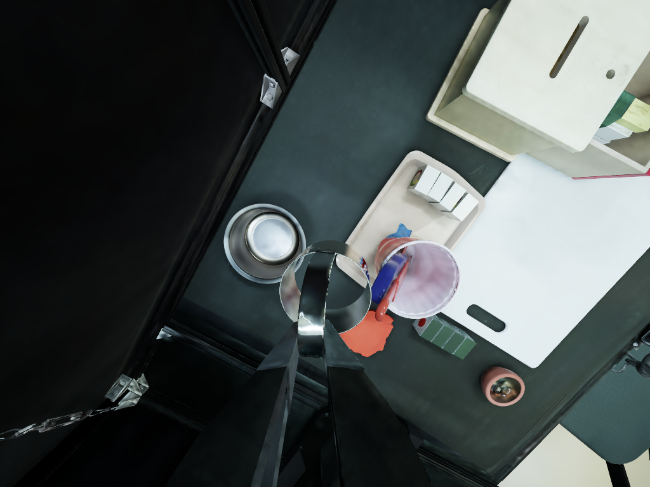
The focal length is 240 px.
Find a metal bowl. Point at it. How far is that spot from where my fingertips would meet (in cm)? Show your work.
Where the fingertips would meet: pixel (311, 325), depth: about 11.6 cm
Metal bowl: pixel (262, 245), depth: about 39.7 cm
Ahead = object depth - fingertip depth = 39.7 - 11.6 = 28.1 cm
Right of the fingertips: about -9.8 cm
Down from the fingertips: about -3.6 cm
Straight-line distance = sqrt(ahead^2 + right^2 + down^2) = sqrt(28.1^2 + (-9.8)^2 + (-3.6)^2) = 30.0 cm
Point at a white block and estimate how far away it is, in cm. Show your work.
Location: (452, 199)
Opposite edges: (437, 209), (457, 183)
Size in the image = sqrt((457 - 437)^2 + (209 - 183)^2) = 33 px
Physical size: about 4.8 cm
Depth = focal length * physical size / size in the image = 240 * 4.8 / 33 = 34.9 cm
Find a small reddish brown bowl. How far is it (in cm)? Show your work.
Location: (501, 394)
Opposite edges: (493, 403), (509, 370)
Size in the image = sqrt((509 - 493)^2 + (403 - 370)^2) = 37 px
Physical size: about 6.7 cm
Depth = focal length * physical size / size in the image = 240 * 6.7 / 37 = 43.5 cm
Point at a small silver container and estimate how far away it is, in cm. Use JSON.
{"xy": [309, 314], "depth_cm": 10.3}
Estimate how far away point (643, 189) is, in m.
0.364
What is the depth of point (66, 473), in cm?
33.3
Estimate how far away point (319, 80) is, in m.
0.344
